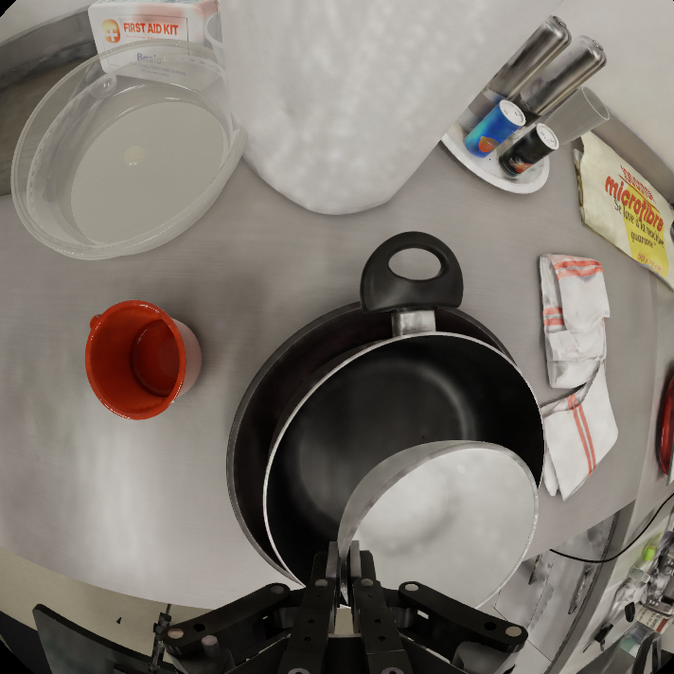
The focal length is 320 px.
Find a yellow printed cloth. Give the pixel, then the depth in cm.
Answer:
(603, 187), 41.0 cm

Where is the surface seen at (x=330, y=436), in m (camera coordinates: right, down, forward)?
(-0.006, 0.098, 0.304)

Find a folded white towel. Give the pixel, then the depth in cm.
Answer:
(567, 336), 34.9 cm

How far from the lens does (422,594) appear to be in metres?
0.096

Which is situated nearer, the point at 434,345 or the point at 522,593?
the point at 434,345

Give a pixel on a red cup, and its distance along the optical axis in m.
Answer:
(149, 341), 0.281 m

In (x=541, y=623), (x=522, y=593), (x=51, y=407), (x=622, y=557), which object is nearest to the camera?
(x=51, y=407)

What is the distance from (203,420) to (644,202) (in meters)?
0.920

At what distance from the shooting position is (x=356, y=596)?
0.324 feet

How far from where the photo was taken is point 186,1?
172 mm

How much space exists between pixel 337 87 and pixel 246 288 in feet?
0.677

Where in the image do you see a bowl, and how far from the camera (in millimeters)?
[88, 134], 240 millimeters

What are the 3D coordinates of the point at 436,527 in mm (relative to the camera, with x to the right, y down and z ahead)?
(77, 151, 213)

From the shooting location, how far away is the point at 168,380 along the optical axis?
28.3cm

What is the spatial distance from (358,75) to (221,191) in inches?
8.59

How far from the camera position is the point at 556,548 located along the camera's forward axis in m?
0.643

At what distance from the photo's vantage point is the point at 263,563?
0.956 feet

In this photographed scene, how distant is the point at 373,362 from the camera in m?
0.312

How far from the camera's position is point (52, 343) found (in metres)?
0.259

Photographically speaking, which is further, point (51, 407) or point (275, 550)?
point (51, 407)

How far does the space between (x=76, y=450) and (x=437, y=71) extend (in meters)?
0.458
